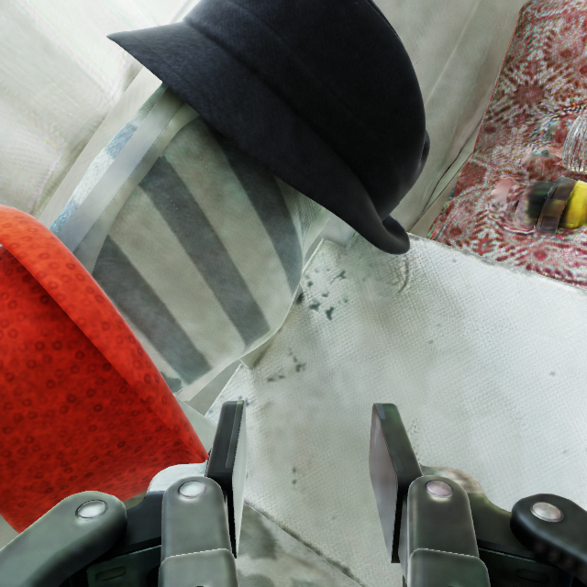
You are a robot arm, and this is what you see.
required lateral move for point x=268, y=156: left
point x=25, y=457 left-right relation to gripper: left
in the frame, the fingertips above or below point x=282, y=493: above
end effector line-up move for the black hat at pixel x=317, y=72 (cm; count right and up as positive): [1, 11]
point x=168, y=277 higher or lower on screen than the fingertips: higher
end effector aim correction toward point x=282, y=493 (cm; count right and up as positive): [-1, -18]
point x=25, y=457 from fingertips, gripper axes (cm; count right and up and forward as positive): [-13, -7, 9]
